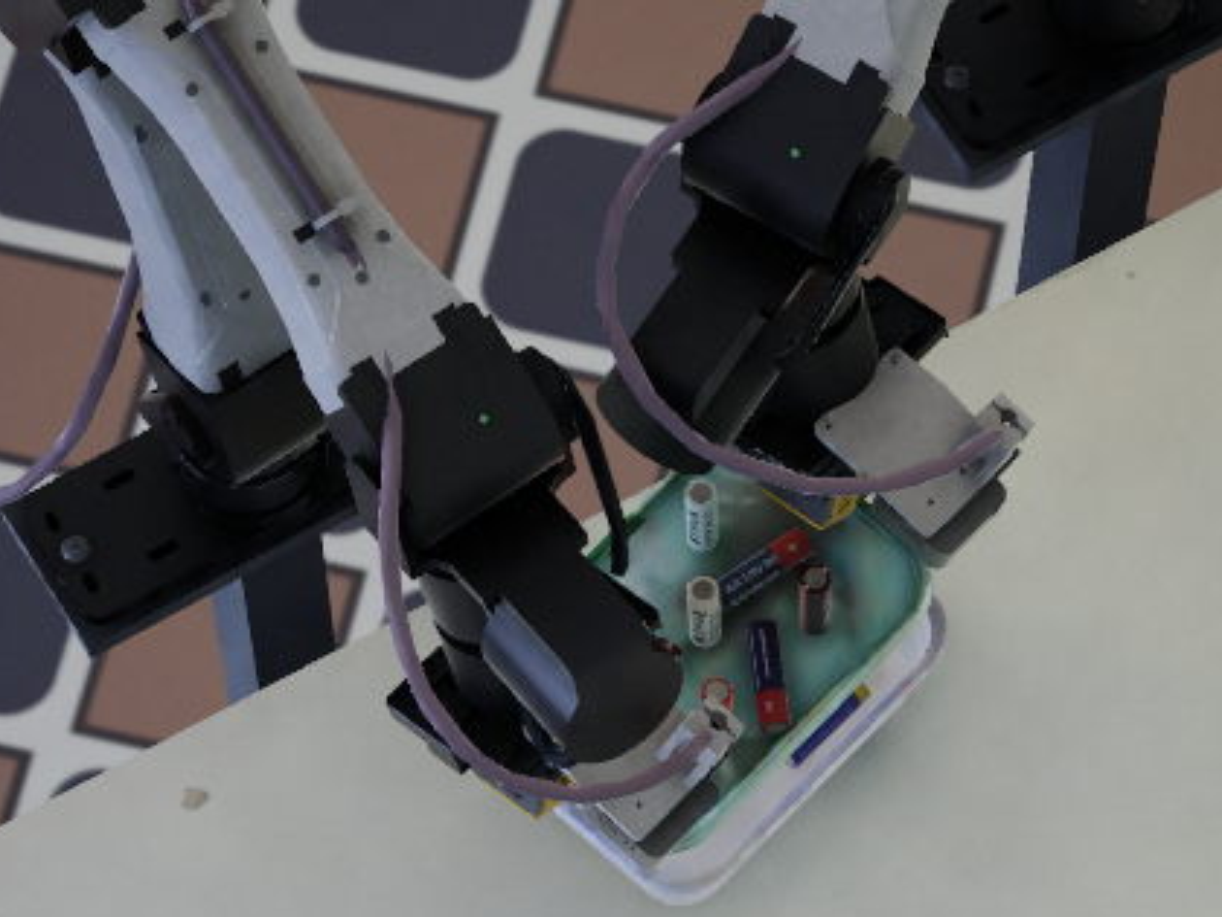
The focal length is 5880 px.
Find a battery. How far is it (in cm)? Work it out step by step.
Position in the image: (757, 647)
Edge pixels: (760, 620), (776, 733)
Size in the image = √((776 - 760)² + (733 - 620)²) = 114 px
Physical size ≈ 5.0 cm
Depth = focal length × physical size / size in the image = 5880 × 5.0 / 114 = 257.9 cm
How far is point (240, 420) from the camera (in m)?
2.47
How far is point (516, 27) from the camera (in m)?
3.59
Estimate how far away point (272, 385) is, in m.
2.47
